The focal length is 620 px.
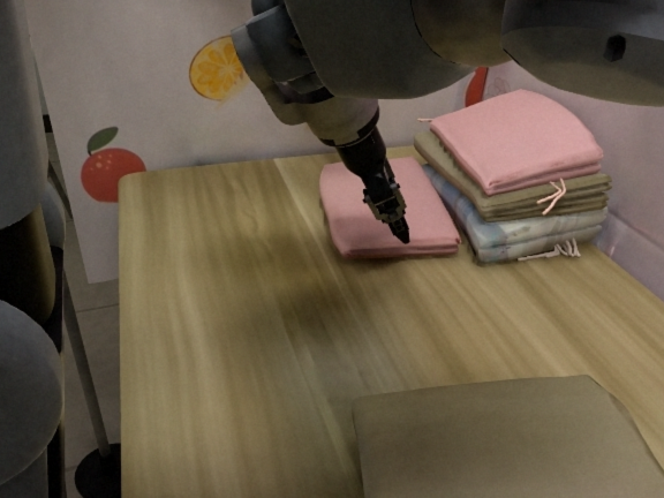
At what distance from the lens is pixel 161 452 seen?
20.50 inches

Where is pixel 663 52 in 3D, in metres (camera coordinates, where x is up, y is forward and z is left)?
(0.062, 0.197, -0.105)

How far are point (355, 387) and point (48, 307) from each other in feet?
0.929

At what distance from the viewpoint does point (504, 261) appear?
30.83 inches

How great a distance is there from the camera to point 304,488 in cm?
49.4

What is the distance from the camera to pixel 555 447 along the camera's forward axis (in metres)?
0.421

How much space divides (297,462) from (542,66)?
15.35 inches

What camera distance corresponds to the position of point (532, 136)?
807 millimetres

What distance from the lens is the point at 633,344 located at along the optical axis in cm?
65.1

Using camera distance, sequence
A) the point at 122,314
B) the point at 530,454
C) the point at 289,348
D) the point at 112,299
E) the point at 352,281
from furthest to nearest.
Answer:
the point at 112,299
the point at 352,281
the point at 122,314
the point at 289,348
the point at 530,454

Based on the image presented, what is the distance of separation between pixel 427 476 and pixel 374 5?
0.295 m

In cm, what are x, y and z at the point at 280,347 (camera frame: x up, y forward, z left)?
(-10.1, 63.6, 5.3)

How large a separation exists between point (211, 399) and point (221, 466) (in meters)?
0.077

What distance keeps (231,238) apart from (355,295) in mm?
204

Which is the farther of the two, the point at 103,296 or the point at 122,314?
the point at 103,296

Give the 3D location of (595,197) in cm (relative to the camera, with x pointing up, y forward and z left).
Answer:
(6.3, 76.5, -32.4)

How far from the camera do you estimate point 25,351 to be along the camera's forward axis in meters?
0.356

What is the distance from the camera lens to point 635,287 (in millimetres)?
739

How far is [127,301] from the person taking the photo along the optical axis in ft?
2.290

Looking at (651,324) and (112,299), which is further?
(112,299)

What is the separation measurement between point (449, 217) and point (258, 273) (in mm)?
261

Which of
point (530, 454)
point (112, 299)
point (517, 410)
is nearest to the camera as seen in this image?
point (530, 454)

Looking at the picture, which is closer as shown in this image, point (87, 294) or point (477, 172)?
point (477, 172)
